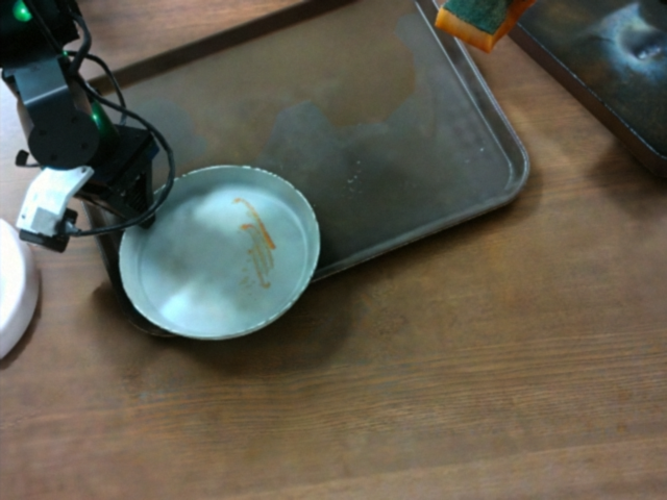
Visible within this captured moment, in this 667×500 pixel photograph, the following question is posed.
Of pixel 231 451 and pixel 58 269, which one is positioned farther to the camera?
pixel 58 269

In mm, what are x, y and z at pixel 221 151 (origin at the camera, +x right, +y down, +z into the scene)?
(-109, -96, 1201)

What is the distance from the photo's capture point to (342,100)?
1.223 meters

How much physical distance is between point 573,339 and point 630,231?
4.89 inches

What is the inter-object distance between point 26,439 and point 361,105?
1.479ft

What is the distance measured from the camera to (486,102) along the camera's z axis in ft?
3.950

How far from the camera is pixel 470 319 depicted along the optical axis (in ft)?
3.657

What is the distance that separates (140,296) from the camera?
44.06 inches

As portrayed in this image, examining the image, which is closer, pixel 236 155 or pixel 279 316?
pixel 279 316

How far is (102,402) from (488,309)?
14.00 inches

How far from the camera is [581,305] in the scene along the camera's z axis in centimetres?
111.7

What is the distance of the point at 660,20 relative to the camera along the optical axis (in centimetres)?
125.2

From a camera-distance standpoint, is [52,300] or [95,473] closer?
[95,473]

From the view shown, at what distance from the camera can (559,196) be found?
1169 millimetres

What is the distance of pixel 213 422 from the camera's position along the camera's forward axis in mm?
1079

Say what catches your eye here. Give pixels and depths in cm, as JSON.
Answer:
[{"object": "pale green plate", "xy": [236, 242], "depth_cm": 114.3}]

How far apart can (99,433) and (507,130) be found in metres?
0.476

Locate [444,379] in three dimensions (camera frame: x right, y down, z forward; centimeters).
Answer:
(9.8, 11.5, 108.9)
